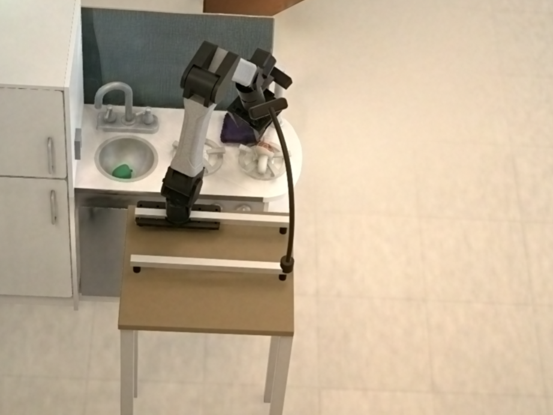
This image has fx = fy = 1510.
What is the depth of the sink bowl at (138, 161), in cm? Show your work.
True size: about 16.3 cm
Opposite edges: (94, 158), (158, 158)
Size in pixels = 158 - 94 = 64 px
Distance = focal length * true size / size in pixels = 1510 * 16.3 / 64 = 384.6 cm
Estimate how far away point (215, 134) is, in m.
3.948
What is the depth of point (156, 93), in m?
4.034
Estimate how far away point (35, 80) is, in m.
3.501
